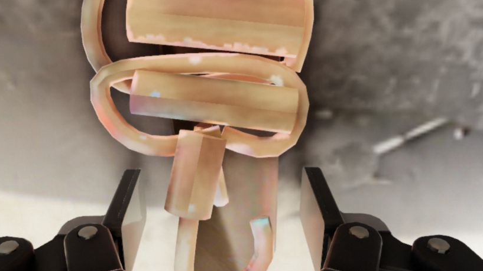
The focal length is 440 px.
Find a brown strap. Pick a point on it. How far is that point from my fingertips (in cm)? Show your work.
Where the fingertips would meet: at (222, 185), depth ~ 16.4 cm
Brown strap: at (239, 68), depth ~ 13.0 cm
Forward = object depth - fingertip depth = 13.0 - 16.4 = -3.4 cm
Right of the fingertips ~ 0.5 cm
Down from the fingertips ~ -4.0 cm
Total distance = sqrt(forward**2 + right**2 + down**2) = sqrt((-3.4)**2 + 0.5**2 + (-4.0)**2) = 5.3 cm
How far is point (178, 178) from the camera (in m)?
0.131
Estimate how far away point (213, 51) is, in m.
0.145
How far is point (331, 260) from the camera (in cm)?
10.3
